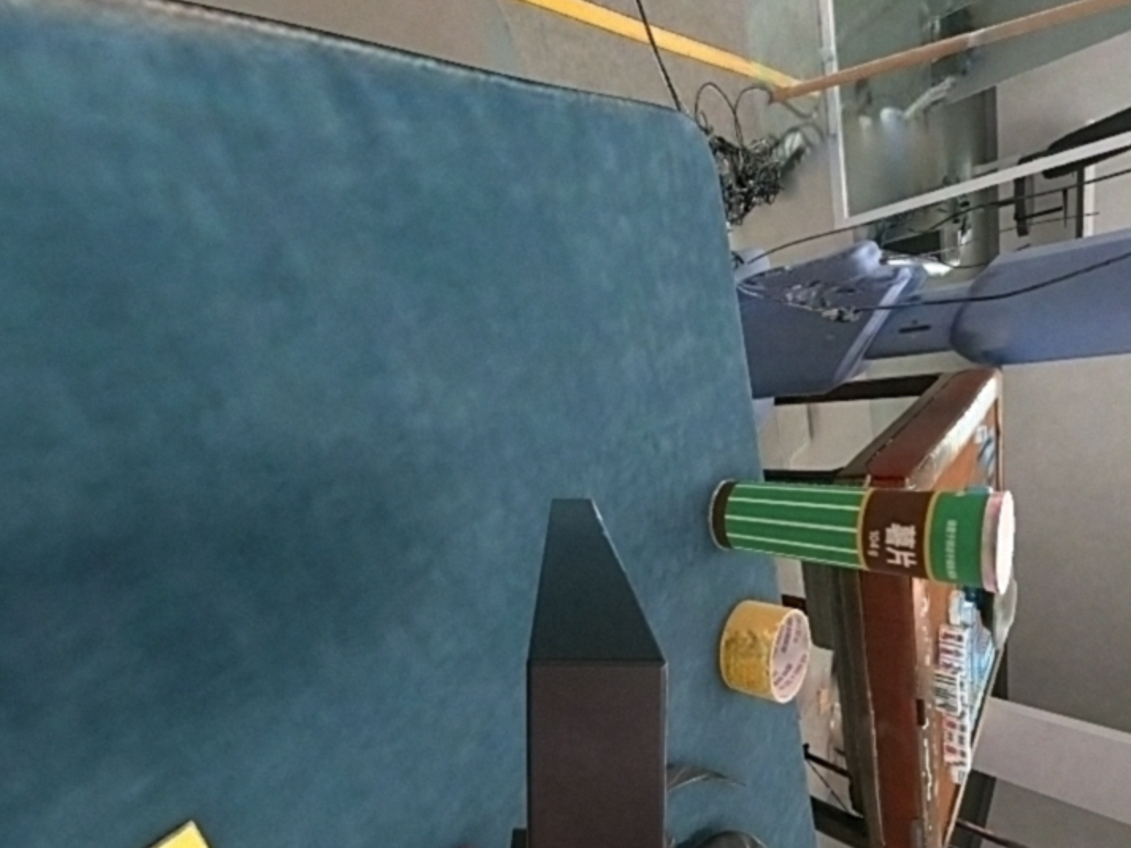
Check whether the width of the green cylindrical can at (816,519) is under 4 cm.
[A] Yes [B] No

B

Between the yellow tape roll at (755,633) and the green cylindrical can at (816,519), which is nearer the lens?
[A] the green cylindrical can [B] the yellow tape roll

A

